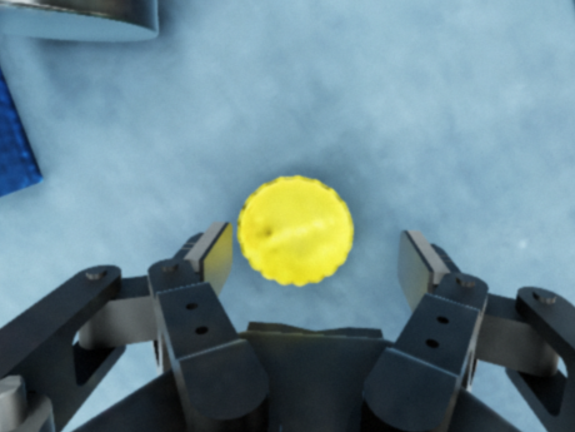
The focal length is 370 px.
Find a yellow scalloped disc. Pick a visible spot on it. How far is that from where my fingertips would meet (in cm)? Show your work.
Where the fingertips would meet: pixel (314, 248), depth ≈ 15.2 cm
Yellow scalloped disc: pixel (291, 248), depth ≈ 17.0 cm
Forward = object depth - fingertip depth = 17.0 - 15.2 = 1.8 cm
Right of the fingertips ≈ -1.0 cm
Down from the fingertips ≈ 0.5 cm
Straight-line distance = √(forward² + right² + down²) = √(1.8² + (-1.0)² + 0.5²) = 2.1 cm
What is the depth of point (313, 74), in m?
0.158
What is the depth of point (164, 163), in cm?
16.9
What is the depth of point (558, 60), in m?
0.153
